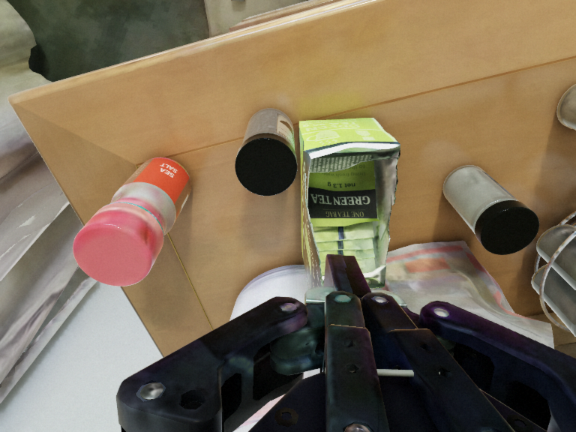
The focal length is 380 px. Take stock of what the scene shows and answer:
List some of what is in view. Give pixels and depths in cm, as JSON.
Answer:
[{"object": "spice rack", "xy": [569, 238], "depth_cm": 35.8}, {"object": "seasoning bottle", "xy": [151, 182], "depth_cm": 31.1}, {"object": "spice bottle", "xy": [462, 196], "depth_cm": 34.0}, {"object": "green tea box", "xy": [350, 184], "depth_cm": 33.8}]

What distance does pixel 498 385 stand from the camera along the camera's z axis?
0.348 ft

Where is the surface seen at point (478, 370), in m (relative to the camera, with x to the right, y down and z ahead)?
(0.059, 0.048, 0.117)

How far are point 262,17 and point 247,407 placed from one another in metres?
0.83

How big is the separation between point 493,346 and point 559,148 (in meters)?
0.34

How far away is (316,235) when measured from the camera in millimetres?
357

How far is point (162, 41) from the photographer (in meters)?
1.12

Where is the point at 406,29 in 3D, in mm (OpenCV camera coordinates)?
(97, -153, 311)

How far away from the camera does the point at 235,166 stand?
0.27 metres

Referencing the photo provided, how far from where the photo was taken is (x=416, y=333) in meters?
0.10

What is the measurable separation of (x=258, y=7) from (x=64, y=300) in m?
0.99

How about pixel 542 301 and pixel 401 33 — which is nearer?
pixel 401 33

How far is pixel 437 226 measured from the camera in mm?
405

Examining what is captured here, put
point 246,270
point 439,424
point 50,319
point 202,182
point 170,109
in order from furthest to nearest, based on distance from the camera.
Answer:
point 50,319 → point 246,270 → point 202,182 → point 170,109 → point 439,424

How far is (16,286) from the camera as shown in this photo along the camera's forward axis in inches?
32.21

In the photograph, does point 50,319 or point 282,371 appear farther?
point 50,319

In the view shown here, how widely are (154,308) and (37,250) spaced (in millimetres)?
608

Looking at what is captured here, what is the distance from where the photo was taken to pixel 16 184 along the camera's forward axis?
2.855 ft
